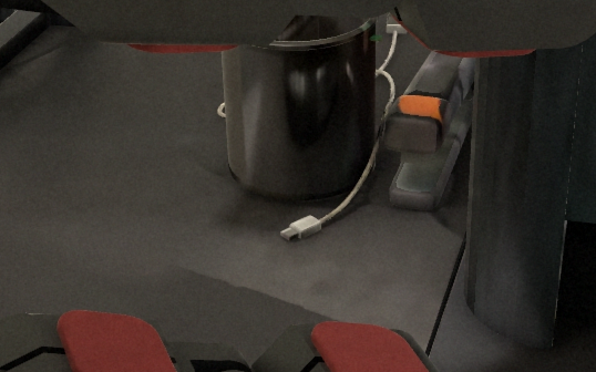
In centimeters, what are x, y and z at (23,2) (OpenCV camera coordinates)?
(-17.4, -11.6, 86.8)

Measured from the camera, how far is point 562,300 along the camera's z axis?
0.665 metres

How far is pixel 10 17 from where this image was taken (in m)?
0.958

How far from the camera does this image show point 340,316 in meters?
0.671

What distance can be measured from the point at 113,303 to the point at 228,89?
5.70 inches

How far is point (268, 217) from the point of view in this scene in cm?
75.1

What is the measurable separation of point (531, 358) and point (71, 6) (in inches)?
16.40

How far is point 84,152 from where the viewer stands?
0.820 m

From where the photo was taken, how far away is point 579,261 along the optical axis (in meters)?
0.694

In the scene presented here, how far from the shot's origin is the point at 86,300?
27.09 inches

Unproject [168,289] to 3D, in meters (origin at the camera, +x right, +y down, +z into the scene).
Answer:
(-0.067, 0.054, 0.694)

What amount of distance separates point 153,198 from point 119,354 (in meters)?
0.442

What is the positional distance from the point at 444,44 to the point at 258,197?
1.538 ft

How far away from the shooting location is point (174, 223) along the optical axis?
29.49 inches

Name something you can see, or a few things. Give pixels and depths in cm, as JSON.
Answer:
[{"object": "white cord", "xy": [297, 229], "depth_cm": 73.0}]
